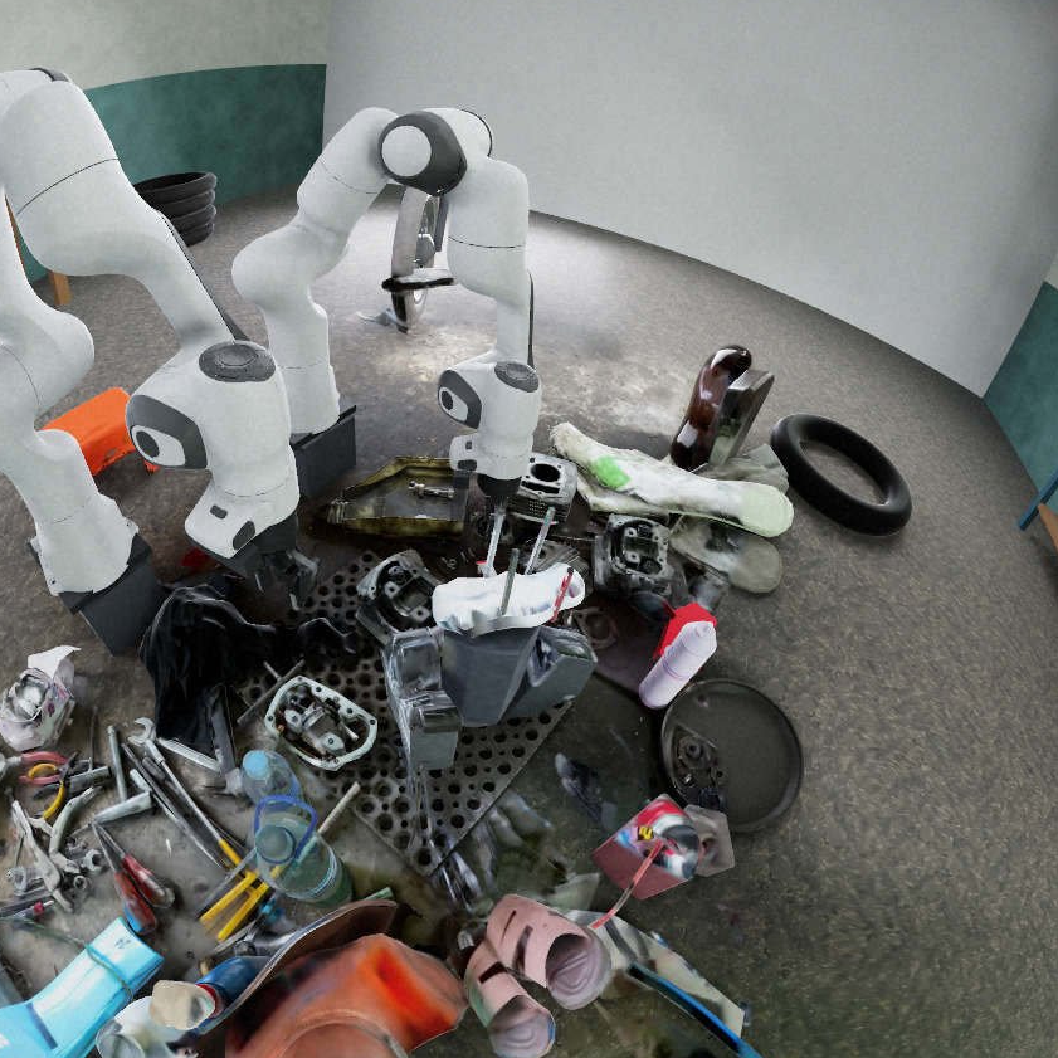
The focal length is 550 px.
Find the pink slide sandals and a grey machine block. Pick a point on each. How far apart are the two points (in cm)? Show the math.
Pink slide sandals: pixel (535, 942), depth ≈ 45.7 cm
Grey machine block: pixel (429, 683), depth ≈ 61.2 cm
Offset across the image ≈ 27.8 cm
Depth offset = 61.2 − 45.7 = 15.5 cm
Distance = √(offset across the image² + depth offset²) = √(27.8² + 15.5²) = 31.8 cm
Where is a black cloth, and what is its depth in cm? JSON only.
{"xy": [190, 664], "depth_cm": 71.3}
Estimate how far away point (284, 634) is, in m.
0.824
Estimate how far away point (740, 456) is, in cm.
140.9
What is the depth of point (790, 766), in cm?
78.2
